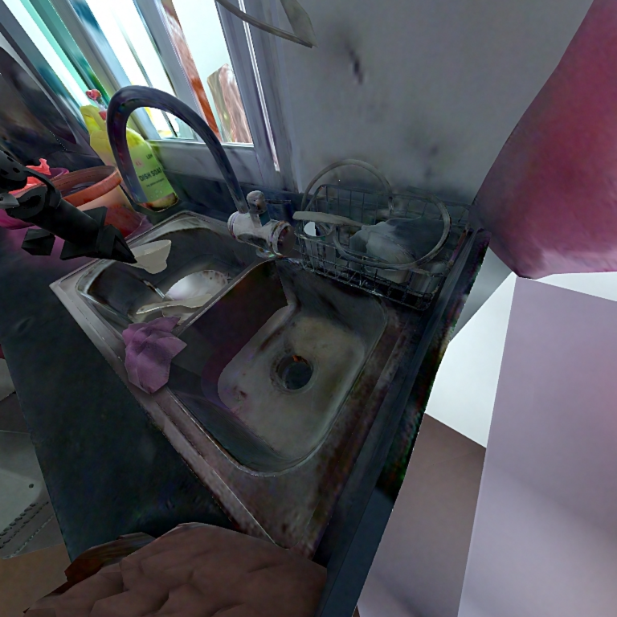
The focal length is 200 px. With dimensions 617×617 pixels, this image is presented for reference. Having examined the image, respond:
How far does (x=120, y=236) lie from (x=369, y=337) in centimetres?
54.6

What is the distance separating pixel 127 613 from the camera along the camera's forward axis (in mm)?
137

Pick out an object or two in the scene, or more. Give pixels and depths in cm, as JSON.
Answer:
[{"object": "small white bowl", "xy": [157, 258], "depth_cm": 48.3}, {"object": "tap handle", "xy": [259, 202], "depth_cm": 38.2}, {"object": "wire dish basket", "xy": [433, 198], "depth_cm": 27.6}, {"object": "pink cloth", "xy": [140, 360], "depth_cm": 30.3}]

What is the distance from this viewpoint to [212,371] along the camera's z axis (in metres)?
0.45

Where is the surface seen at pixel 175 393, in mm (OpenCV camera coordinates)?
(-201, 128, 307)

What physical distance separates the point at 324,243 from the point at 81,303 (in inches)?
21.89

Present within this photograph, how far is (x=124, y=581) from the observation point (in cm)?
14.8

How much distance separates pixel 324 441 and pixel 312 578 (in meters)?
0.10

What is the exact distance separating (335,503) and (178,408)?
0.23 meters

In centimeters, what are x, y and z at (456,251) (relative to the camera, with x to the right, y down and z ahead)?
(19.3, -7.4, 26.5)

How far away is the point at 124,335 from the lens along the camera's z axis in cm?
34.8

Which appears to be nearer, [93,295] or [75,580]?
[75,580]

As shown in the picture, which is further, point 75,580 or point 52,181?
point 52,181

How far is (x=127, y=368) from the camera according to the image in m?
0.31

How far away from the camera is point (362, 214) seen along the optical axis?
1.228ft

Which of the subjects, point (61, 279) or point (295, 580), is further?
point (61, 279)

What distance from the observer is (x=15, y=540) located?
592 millimetres

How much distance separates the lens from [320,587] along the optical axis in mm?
152
